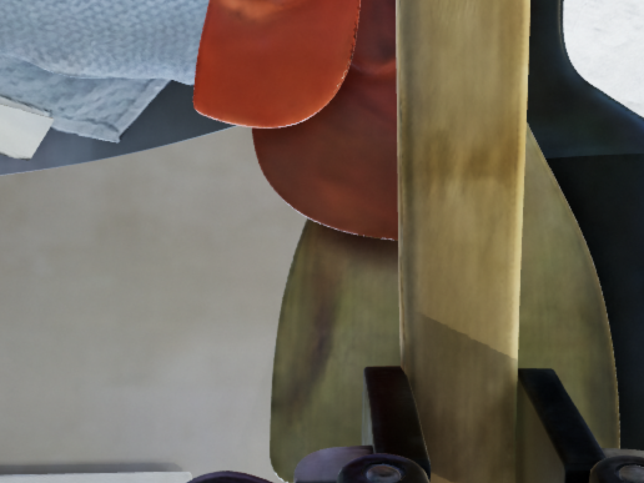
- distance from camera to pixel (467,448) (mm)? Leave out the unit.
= 157
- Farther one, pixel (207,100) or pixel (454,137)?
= pixel (207,100)
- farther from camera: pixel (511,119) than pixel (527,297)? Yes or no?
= no
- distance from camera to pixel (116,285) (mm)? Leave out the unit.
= 894
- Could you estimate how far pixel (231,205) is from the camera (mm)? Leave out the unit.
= 985
